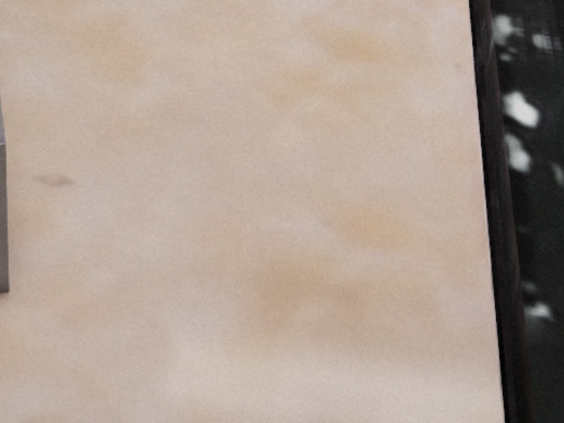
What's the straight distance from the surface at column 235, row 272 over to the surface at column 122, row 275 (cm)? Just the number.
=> 2
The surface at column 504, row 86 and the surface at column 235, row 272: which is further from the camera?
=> surface at column 504, row 86
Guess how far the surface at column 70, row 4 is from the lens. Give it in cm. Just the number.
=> 30
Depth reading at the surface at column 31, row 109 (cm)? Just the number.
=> 27
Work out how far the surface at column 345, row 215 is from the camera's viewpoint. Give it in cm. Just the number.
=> 25
